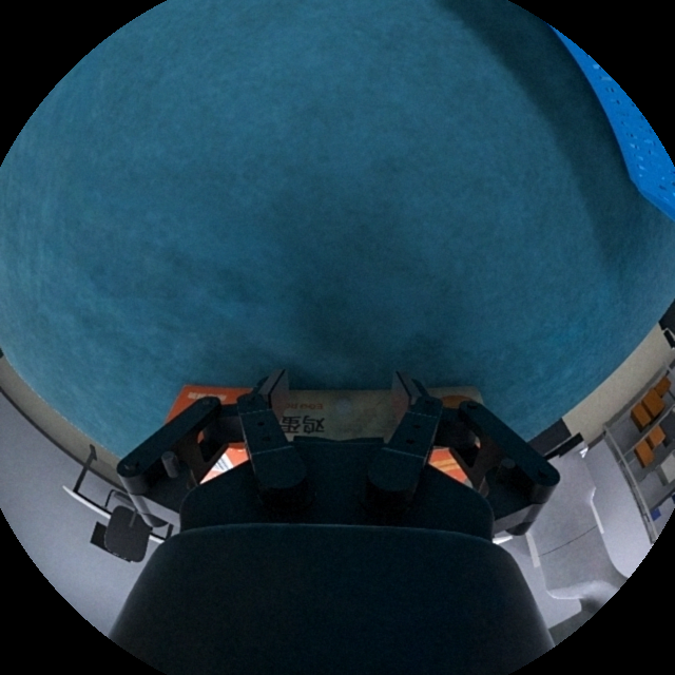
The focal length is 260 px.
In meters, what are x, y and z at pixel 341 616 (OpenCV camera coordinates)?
(0.000, 0.024, 0.013)

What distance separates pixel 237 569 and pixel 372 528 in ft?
0.052

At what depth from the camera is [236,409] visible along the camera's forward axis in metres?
0.106

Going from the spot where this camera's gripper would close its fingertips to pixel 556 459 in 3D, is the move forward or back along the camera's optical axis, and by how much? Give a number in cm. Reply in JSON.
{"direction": "forward", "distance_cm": 11.8}

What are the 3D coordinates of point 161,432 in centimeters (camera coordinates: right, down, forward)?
(-6.3, 3.4, 7.5)

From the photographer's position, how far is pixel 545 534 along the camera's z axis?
0.216 meters

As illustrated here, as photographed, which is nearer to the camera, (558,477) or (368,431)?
(558,477)

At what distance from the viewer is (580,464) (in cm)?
24.9

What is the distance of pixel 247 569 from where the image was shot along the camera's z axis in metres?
0.018

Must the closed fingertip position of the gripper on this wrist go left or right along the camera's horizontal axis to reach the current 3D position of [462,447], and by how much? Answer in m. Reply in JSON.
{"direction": "right", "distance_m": 0.053}

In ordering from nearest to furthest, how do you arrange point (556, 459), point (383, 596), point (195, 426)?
point (383, 596) < point (195, 426) < point (556, 459)

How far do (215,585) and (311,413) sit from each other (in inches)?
5.85

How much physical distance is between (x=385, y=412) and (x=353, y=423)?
22mm

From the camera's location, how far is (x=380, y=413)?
0.162 meters

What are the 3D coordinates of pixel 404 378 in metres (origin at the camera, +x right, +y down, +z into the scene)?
(0.036, 0.022, 0.135)

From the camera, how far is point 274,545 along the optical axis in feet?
0.069

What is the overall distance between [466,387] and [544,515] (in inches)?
12.39

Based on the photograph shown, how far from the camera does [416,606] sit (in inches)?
0.54

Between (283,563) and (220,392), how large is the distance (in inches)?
6.90

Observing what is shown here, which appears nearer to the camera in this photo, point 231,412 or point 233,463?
point 231,412

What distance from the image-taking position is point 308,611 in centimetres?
1.3

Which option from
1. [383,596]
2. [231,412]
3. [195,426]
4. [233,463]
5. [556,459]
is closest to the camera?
[383,596]

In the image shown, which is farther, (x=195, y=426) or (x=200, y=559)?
(x=195, y=426)

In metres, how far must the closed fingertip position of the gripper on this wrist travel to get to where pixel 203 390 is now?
0.106

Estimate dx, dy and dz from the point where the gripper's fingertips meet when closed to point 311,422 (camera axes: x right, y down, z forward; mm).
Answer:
(-18, 24, 5)

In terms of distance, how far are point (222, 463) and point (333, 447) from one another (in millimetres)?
115

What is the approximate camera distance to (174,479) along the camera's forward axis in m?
0.063
